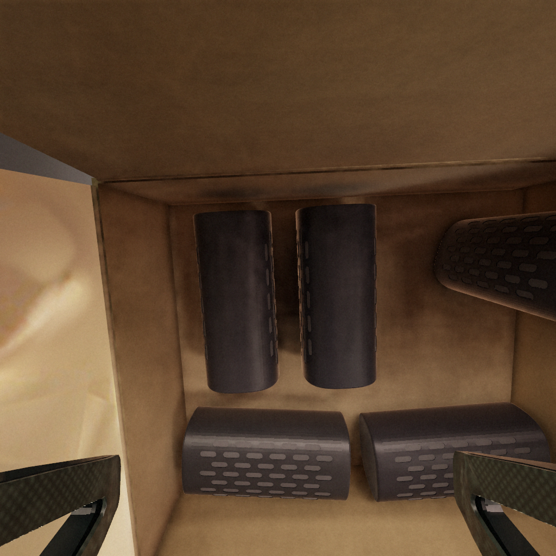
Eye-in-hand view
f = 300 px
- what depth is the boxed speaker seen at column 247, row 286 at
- Roughly 32.9 centimeters.
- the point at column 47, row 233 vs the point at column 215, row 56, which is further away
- The point at column 47, row 233 is the farther one.
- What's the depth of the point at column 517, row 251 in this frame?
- Approximately 27.5 centimeters.
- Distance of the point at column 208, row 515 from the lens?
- About 38.8 centimeters from the camera.
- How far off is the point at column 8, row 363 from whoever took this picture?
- That's 19.6 centimeters.
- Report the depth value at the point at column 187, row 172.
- I'd say 25.2 centimeters.
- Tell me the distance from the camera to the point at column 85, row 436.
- I'd estimate 25.1 centimeters.
